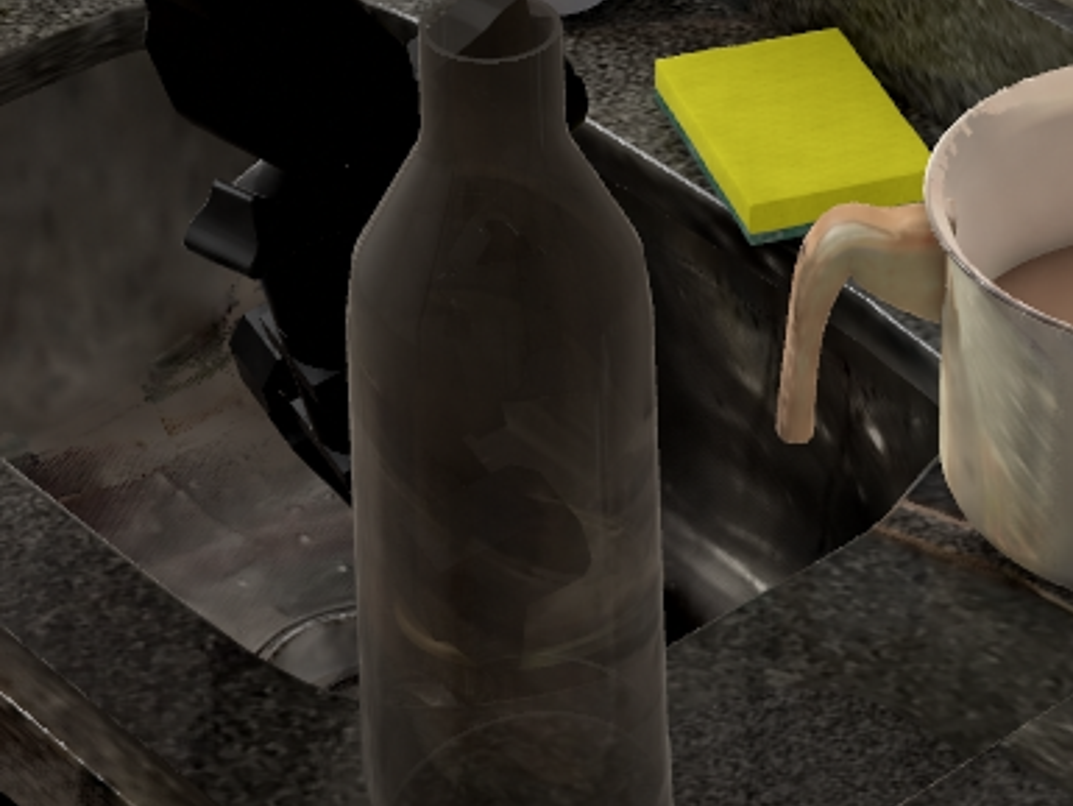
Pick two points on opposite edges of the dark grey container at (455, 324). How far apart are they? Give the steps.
Real size ≈ 8.1 cm
Opposite edges: (351, 478), (657, 466)
Size in the image = sqrt((657 - 351)^2 + (478 - 466)^2) = 306 px
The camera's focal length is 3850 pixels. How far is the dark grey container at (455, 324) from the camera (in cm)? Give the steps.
Distance from the camera = focal length * real size / size in the image = 3850 * 8.1 / 306 = 101.9 cm
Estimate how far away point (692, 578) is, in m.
1.479
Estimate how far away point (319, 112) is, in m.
1.240
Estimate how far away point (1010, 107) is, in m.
1.254
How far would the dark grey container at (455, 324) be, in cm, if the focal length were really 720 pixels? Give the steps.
Distance from the camera = focal length * real size / size in the image = 720 * 8.1 / 306 = 19.1 cm
